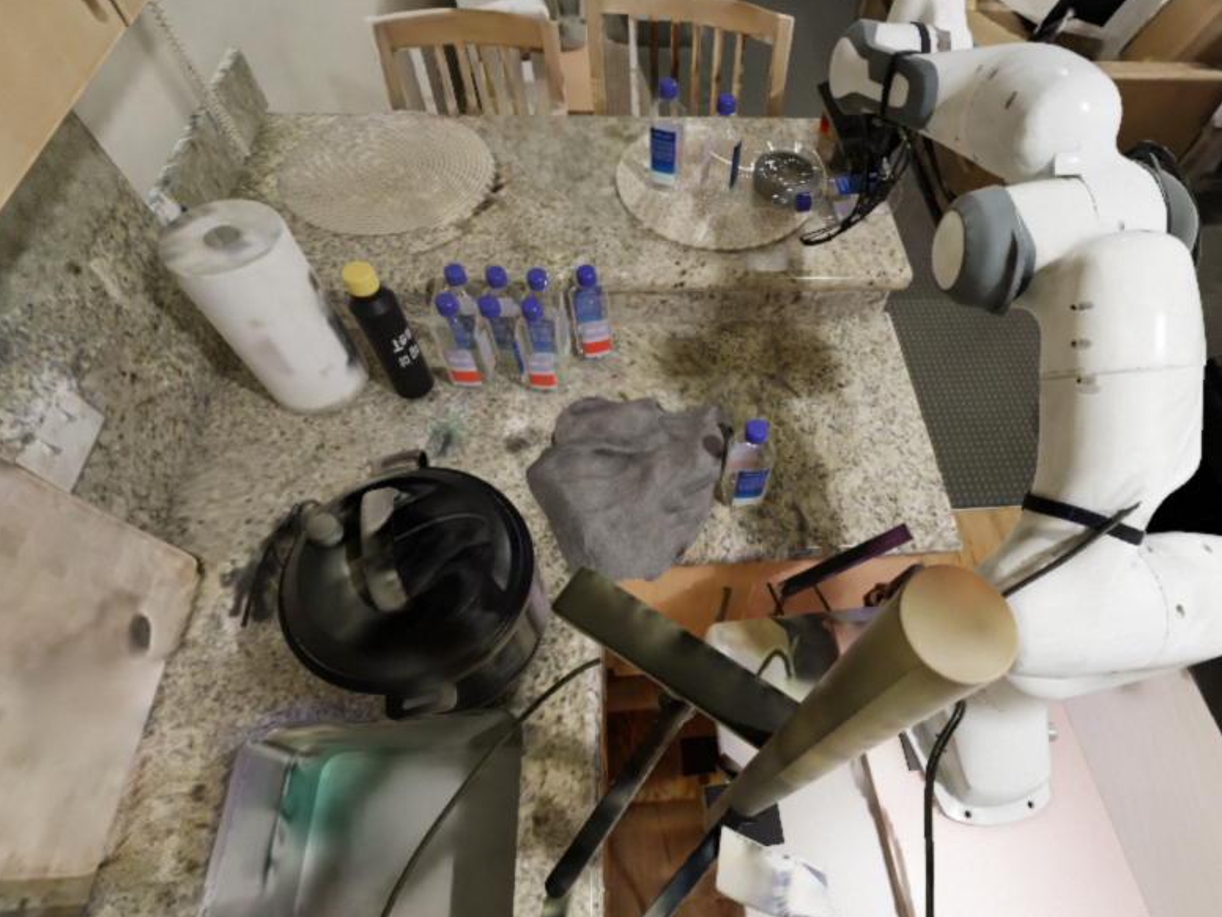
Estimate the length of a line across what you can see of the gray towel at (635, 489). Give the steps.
True span ≈ 28.8 cm
Endpoints: (526, 473), (709, 501)
Span in pixels = √((709 - 526)² + (501 - 473)²) = 185 px
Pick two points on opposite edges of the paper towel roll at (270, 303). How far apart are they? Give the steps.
True span ≈ 15.2 cm
Endpoints: (226, 340), (311, 269)
Span in pixels = √((311 - 226)² + (340 - 269)²) = 111 px
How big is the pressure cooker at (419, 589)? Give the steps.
True span ≈ 30.5 cm
Endpoints: (305, 524), (535, 655)
Span in pixels = √((535 - 305)² + (655 - 524)²) = 265 px
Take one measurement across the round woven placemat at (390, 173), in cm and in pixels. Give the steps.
True span ≈ 36.9 cm
Endpoints: (279, 173), (489, 173)
Span in pixels = 489 - 279 = 210 px
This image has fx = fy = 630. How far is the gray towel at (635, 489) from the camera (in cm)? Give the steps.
Distance = focal length × true span / span in pixels = 630 × 28.8 / 185 = 98.1 cm
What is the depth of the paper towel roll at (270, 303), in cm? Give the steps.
Distance = focal length × true span / span in pixels = 630 × 15.2 / 111 = 86.3 cm
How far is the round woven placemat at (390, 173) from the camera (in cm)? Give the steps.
Distance = focal length × true span / span in pixels = 630 × 36.9 / 210 = 110.7 cm
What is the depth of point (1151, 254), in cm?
45.7
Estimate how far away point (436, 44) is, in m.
1.245
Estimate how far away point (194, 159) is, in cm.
101.1
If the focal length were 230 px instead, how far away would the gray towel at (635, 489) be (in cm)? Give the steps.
Distance = focal length × true span / span in pixels = 230 × 28.8 / 185 = 35.8 cm
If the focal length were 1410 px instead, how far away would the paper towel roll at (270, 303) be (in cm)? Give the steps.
Distance = focal length × true span / span in pixels = 1410 × 15.2 / 111 = 193.1 cm
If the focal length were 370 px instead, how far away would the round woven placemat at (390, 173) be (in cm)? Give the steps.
Distance = focal length × true span / span in pixels = 370 × 36.9 / 210 = 65.0 cm
